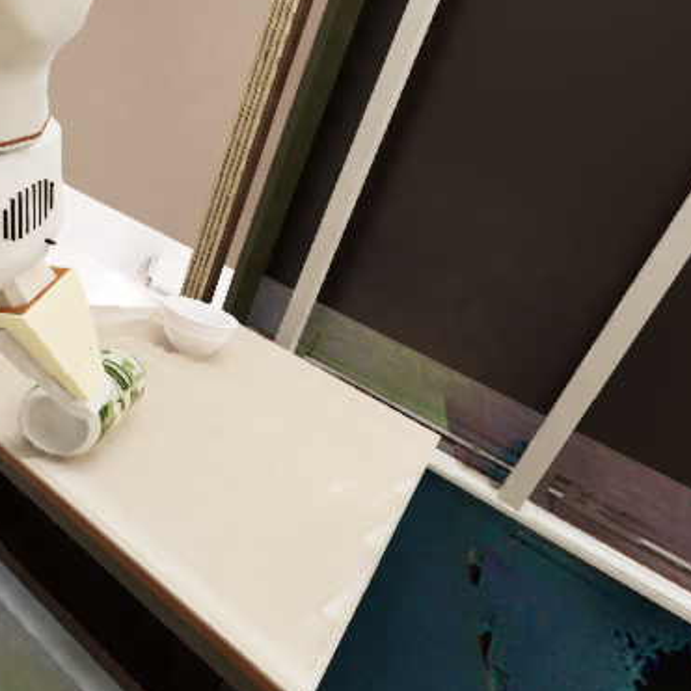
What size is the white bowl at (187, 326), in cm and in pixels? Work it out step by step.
Real size ~ 10.6 cm
Edges: (162, 316), (228, 338)
Apparent size = sqrt((228 - 162)**2 + (338 - 316)**2) = 70 px
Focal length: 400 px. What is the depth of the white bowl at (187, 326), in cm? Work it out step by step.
Depth = focal length * real size / apparent size = 400 * 10.6 / 70 = 60.6 cm
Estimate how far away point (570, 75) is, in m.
0.767
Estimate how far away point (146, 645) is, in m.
0.427
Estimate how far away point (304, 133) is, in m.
0.938
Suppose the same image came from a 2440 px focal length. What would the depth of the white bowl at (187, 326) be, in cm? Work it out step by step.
Depth = focal length * real size / apparent size = 2440 * 10.6 / 70 = 369.5 cm
